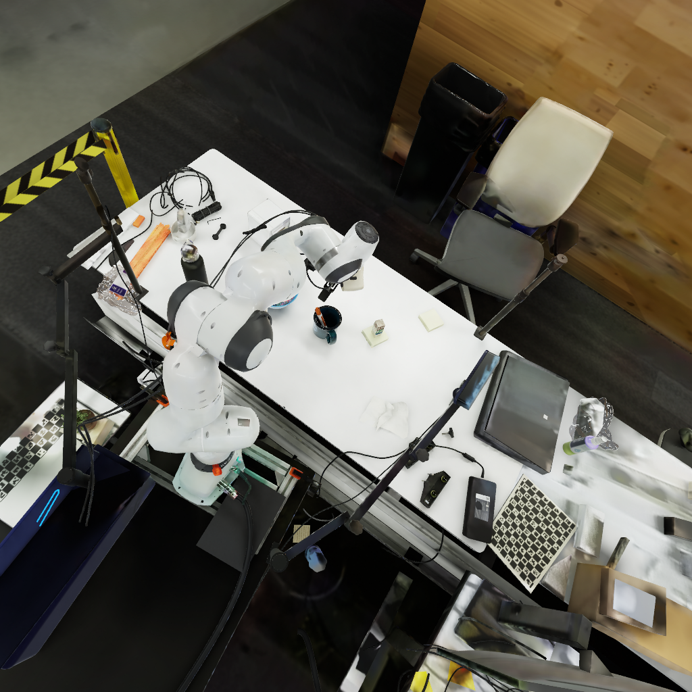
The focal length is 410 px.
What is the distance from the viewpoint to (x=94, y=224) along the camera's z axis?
2.48m

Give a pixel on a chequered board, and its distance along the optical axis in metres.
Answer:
(524, 536), 1.395 metres

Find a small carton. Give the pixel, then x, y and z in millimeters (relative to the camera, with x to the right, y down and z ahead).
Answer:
[637, 603], at (857, 756, 1212)

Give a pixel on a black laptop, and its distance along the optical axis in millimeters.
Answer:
(518, 410), 1561 millimeters

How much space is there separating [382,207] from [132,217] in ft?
5.85

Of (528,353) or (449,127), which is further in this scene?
(528,353)

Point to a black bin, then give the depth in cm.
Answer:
(471, 101), 237.6 cm

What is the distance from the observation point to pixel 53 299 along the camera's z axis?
2245 mm

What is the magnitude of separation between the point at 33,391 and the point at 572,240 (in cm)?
277.1

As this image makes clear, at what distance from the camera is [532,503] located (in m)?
1.45

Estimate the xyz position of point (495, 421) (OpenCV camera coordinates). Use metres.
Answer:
(0.550, 0.278, 1.523)

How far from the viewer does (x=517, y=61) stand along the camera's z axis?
7.291ft

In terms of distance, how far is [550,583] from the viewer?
1349mm

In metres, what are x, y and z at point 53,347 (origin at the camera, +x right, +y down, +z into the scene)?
(-0.760, 0.003, 1.070)

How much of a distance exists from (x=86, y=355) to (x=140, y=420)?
42.57 inches

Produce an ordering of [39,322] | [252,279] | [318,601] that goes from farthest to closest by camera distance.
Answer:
[39,322] → [318,601] → [252,279]

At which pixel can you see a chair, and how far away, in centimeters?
(561,154), 203.0 centimeters

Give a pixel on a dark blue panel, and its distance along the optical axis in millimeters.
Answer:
[8,544], 953 millimeters

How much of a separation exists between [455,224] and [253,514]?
71.32 inches

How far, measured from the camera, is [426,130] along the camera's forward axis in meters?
2.41

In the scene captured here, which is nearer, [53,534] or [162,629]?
[53,534]

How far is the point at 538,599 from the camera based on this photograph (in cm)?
205.8

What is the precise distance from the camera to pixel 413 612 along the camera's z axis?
193.8 centimetres
